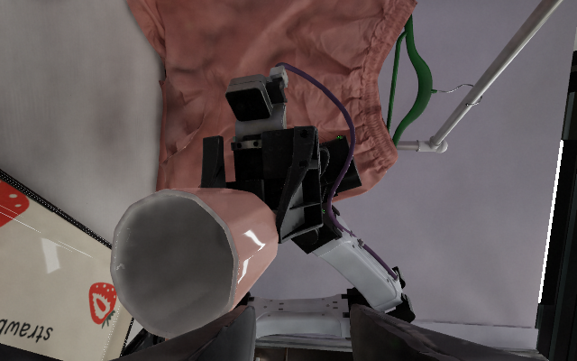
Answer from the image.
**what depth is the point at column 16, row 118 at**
The point at column 16, row 118 lies at roughly 271 mm from the camera.

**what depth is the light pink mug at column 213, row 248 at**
The light pink mug at column 213, row 248 lies at roughly 264 mm from the camera.

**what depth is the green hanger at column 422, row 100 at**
The green hanger at column 422, row 100 lies at roughly 521 mm from the camera.

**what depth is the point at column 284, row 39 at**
The point at column 284, row 39 lies at roughly 509 mm from the camera.

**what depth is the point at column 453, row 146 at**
The point at column 453, row 146 lies at roughly 822 mm from the camera.

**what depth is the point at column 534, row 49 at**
The point at column 534, row 49 lies at roughly 770 mm from the camera.

